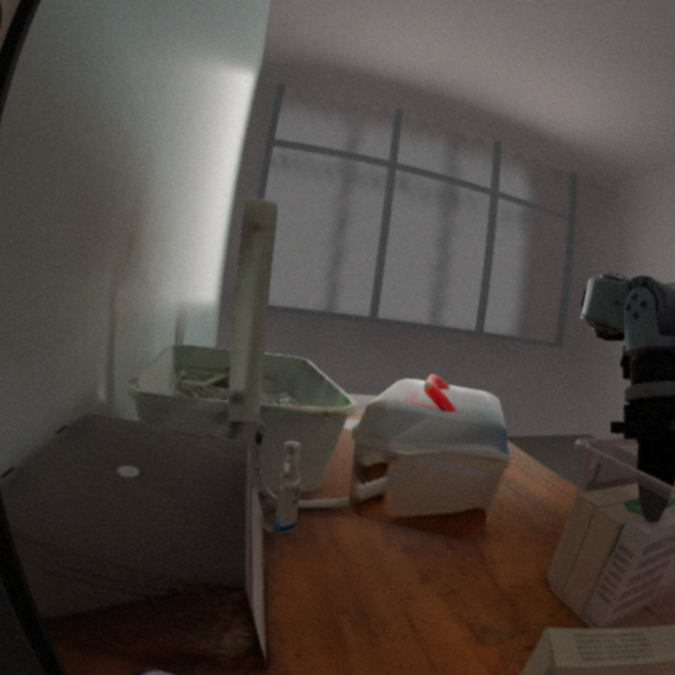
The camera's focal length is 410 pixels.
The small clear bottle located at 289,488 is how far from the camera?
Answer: around 0.396 m
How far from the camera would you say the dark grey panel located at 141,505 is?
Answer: around 0.245 m
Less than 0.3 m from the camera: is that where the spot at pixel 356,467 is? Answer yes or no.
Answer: no
